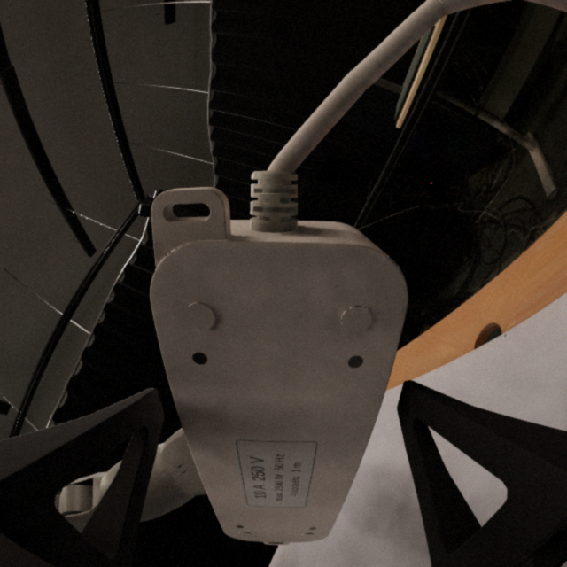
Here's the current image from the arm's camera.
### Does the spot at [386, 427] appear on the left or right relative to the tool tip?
right

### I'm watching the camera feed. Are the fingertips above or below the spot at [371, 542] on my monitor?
Above

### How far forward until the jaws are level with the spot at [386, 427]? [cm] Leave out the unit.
21.7

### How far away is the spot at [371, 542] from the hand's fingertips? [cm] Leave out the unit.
32.2

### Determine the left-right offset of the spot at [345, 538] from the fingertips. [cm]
right by 8.9

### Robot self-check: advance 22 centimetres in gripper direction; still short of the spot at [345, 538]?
No

